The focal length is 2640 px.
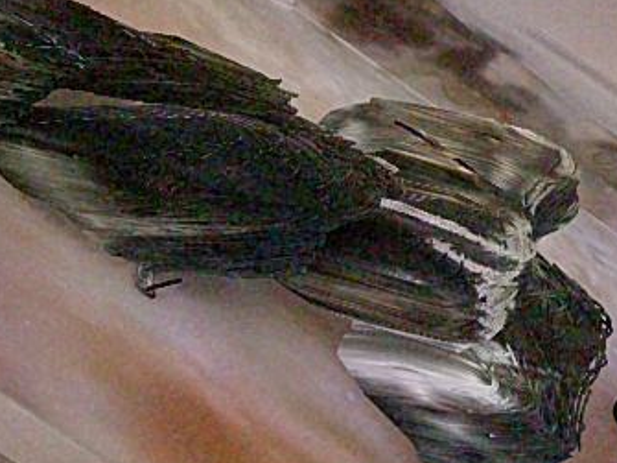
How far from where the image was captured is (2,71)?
0.96 metres

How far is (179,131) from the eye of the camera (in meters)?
1.01

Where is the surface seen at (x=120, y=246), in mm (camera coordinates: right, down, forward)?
(-70, 5, 984)

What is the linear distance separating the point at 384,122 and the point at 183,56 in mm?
137

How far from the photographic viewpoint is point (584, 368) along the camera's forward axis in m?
1.05

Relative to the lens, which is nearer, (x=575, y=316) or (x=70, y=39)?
(x=70, y=39)

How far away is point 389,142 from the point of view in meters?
1.14

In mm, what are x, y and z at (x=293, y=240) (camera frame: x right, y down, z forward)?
(-6, 3, 998)

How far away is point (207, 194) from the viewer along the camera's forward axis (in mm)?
981

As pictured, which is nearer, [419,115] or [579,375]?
[579,375]

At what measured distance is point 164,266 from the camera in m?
0.99

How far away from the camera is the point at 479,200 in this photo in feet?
3.60

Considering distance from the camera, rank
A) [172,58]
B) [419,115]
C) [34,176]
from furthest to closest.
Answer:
[419,115], [172,58], [34,176]

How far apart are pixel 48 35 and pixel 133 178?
6.3cm

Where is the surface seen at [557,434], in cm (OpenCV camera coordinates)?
(9.5, 7.8, 101.5)

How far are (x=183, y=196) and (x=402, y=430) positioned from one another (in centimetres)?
13.0

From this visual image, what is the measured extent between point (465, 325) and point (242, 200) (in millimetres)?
106

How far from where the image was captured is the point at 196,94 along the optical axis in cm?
104.8

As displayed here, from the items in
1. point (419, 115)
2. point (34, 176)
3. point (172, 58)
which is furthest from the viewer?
point (419, 115)

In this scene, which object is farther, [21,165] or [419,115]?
[419,115]

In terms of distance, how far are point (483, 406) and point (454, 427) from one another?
0.045 ft

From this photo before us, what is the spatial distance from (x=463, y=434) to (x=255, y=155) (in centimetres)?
13.3

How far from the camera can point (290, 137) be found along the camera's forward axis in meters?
1.04
